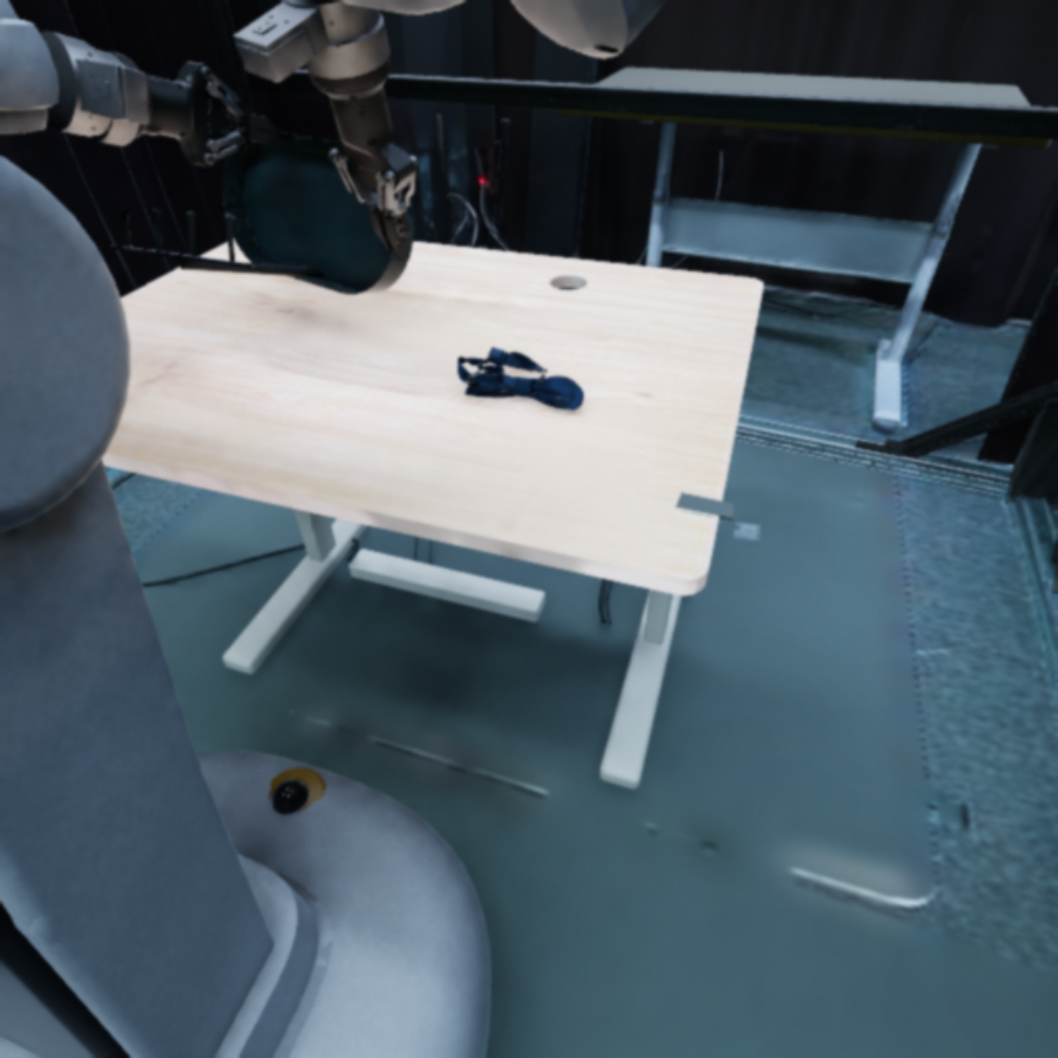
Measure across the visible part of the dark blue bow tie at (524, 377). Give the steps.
Actual size ≈ 12.7 cm
Edges: (458, 367), (580, 386)
Size in the image = sqrt((580 - 458)^2 + (386 - 367)^2) = 123 px
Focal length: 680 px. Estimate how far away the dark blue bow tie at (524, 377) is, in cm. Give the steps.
Distance = focal length * actual size / size in the image = 680 * 12.7 / 123 = 70.2 cm
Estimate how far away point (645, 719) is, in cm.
109.1
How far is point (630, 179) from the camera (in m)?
2.350
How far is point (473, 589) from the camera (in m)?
1.309
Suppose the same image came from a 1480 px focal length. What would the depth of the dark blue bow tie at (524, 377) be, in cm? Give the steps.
Distance = focal length * actual size / size in the image = 1480 * 12.7 / 123 = 152.8 cm
